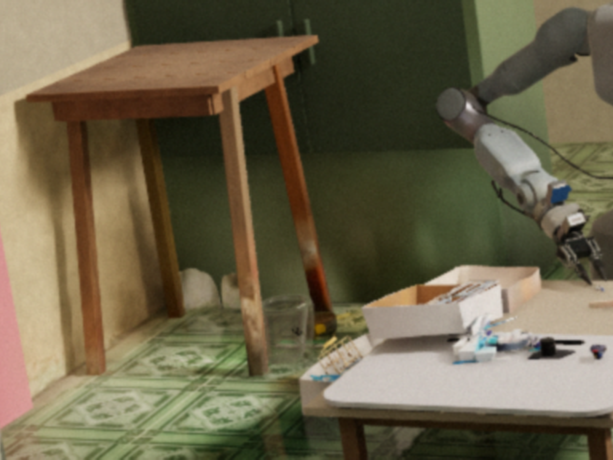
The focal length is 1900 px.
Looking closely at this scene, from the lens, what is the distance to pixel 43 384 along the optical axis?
4.806 meters

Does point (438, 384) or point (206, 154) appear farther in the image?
point (206, 154)

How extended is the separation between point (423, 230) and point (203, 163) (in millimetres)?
659

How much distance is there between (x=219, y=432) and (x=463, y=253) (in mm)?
940

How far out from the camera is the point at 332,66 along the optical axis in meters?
4.943

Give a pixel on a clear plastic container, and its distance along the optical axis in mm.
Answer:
[297, 334], 4701 mm

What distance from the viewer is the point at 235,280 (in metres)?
5.212

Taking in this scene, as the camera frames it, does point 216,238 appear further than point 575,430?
Yes

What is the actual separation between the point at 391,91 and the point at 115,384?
1.028 metres

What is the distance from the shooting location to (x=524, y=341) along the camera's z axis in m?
3.756

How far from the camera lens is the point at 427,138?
192.43 inches

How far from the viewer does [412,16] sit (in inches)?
189.23

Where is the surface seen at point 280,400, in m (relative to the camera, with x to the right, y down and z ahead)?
(-0.062, 0.402, 4.491)

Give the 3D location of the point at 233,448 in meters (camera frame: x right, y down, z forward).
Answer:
(-0.162, 0.487, 4.240)

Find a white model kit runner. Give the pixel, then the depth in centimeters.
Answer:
(494, 281), 393.1 centimeters

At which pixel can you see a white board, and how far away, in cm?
[439,385], 364.4 cm

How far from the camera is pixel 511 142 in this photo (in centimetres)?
446.0

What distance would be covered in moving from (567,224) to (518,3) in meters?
0.985

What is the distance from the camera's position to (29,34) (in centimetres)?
477.1

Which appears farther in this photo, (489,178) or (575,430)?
(489,178)
